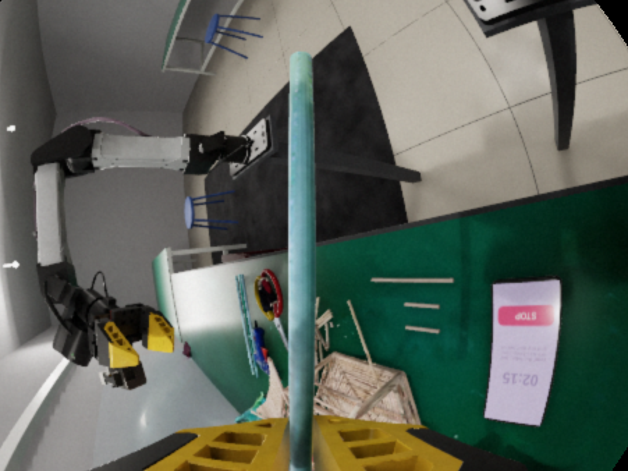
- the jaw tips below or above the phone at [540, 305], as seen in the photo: below
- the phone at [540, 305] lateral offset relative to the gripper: right: 21.8 centimeters
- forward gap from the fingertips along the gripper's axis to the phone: 9.0 centimeters
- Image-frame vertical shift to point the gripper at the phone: up
